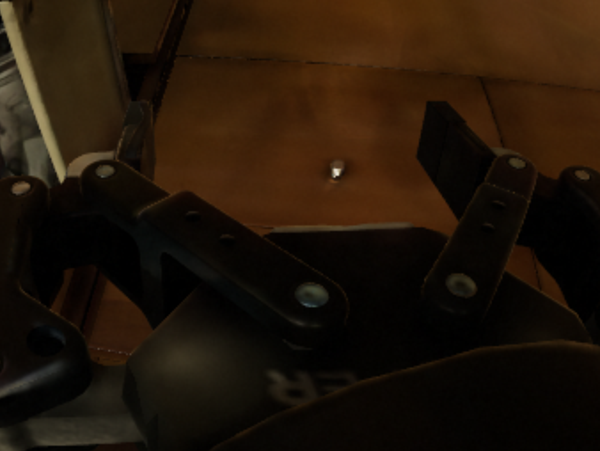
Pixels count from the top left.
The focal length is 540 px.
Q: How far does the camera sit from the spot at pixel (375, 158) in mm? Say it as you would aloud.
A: Four hundred ninety-three millimetres
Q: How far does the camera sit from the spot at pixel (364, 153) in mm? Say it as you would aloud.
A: Four hundred ninety-six millimetres
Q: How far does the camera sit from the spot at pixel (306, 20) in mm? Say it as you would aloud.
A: Six hundred twenty-five millimetres
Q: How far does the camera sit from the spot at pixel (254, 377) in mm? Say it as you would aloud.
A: Seventy-six millimetres
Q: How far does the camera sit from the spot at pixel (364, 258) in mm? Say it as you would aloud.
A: One hundred millimetres
